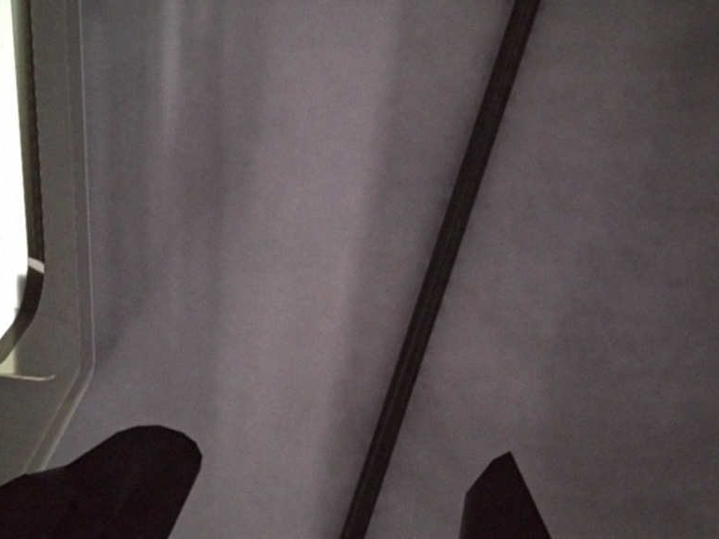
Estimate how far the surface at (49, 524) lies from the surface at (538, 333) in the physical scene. about 12.9cm
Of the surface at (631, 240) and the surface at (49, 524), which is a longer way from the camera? the surface at (631, 240)
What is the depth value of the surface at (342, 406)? about 19.9cm
